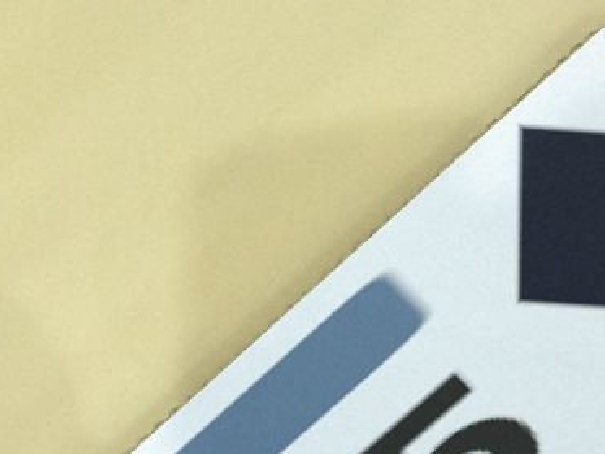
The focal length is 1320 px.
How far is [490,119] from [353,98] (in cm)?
1.5

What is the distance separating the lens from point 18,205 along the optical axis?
0.14 m

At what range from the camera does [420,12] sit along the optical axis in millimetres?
137

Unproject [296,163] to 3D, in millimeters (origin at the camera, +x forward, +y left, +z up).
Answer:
(140, 1, 7)

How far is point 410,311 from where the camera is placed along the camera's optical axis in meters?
0.14

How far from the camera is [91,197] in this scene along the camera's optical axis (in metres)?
0.14

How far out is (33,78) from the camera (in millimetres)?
135

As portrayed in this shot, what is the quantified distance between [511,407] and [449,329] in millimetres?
12

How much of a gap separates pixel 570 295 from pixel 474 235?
13 millimetres

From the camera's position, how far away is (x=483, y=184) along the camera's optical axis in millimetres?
140

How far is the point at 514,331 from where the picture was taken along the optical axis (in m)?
0.14

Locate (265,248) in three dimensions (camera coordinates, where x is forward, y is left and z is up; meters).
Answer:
(0.142, 0.004, -0.002)

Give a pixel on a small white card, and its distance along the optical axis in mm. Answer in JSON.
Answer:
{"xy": [544, 303], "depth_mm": 144}

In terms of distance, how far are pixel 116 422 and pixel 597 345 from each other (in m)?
0.05

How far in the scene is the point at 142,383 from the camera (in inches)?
5.68
